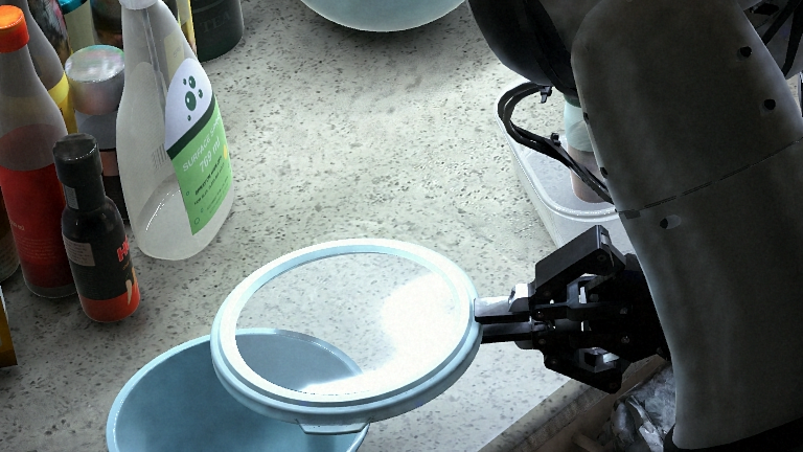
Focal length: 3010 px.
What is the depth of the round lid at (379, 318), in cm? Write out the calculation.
Physical span ≈ 18.8 cm
Edge pixels: (222, 384), (471, 281)
Span in pixels = √((471 - 222)² + (384 - 281)²) = 269 px
Depth = focal length × physical span / span in pixels = 3010 × 18.8 / 269 = 210.4 cm
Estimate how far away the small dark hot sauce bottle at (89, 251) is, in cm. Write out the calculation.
Physical span ≈ 4.6 cm
Edge pixels: (68, 257), (128, 243)
Span in pixels = √((128 - 68)² + (257 - 243)²) = 62 px
Depth = focal length × physical span / span in pixels = 3010 × 4.6 / 62 = 223.3 cm
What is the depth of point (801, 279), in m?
1.542
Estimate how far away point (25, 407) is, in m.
2.222
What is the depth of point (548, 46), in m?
1.629
